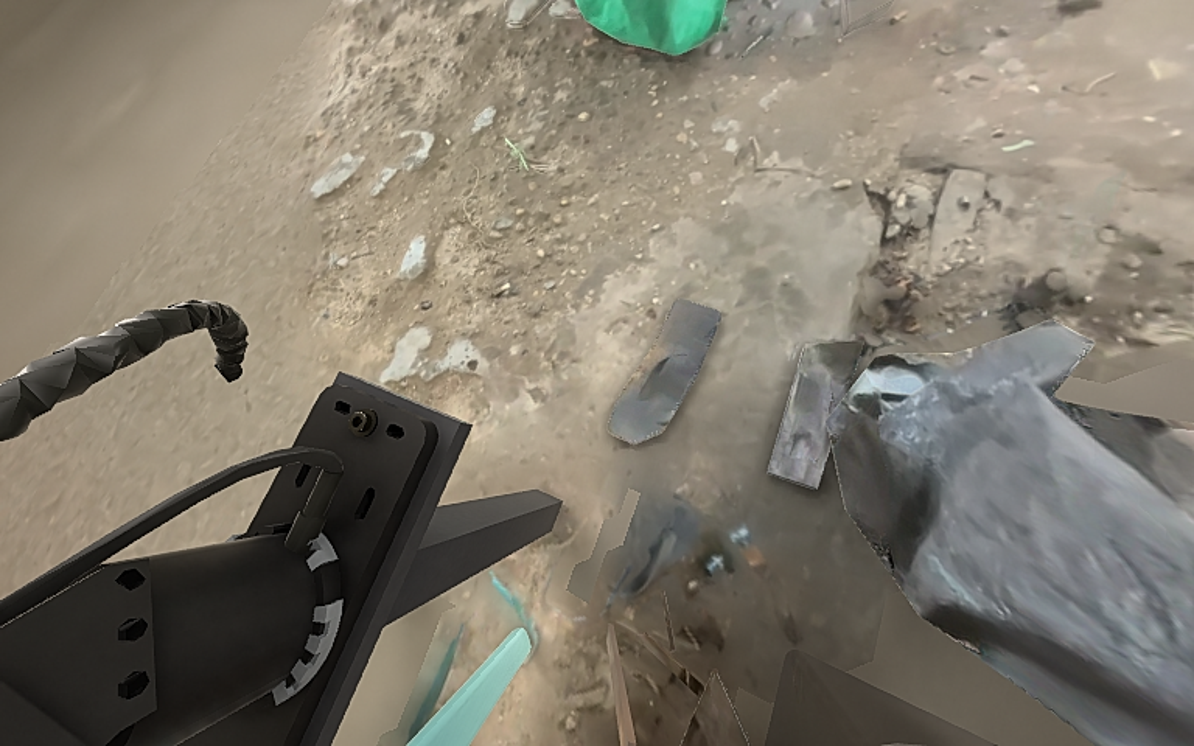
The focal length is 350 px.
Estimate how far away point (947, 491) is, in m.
0.309
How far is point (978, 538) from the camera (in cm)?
27.5
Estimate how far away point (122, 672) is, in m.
0.088
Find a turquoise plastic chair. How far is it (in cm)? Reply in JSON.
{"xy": [462, 714], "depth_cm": 34.8}
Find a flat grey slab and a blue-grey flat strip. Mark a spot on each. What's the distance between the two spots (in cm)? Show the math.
Flat grey slab: at (802, 411), depth ~ 46.3 cm
Blue-grey flat strip: at (687, 319), depth ~ 53.5 cm
Gap across the image ~ 18.7 cm
Depth gap = 53.5 - 46.3 = 7.2 cm
Straight-line distance = sqrt(gap across the image**2 + depth gap**2) = sqrt(18.7**2 + 7.2**2) = 20.0 cm
